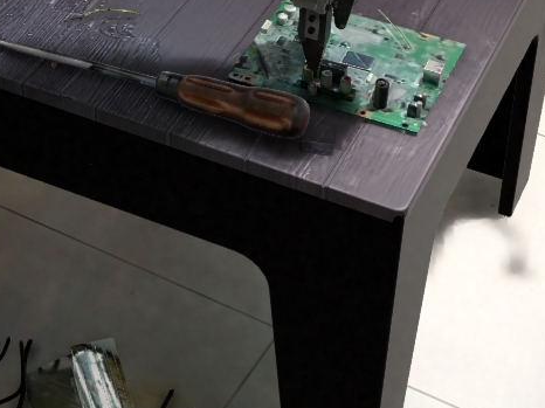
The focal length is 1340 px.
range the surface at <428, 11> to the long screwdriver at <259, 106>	22 centimeters
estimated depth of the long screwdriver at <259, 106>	94 centimeters
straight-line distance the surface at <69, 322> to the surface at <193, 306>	12 centimeters
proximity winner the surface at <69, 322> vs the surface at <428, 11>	the surface at <428, 11>
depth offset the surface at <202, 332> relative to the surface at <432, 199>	33 centimeters
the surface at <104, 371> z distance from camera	123 centimeters
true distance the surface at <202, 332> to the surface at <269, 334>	7 centimeters
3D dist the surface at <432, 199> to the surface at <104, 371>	39 centimeters
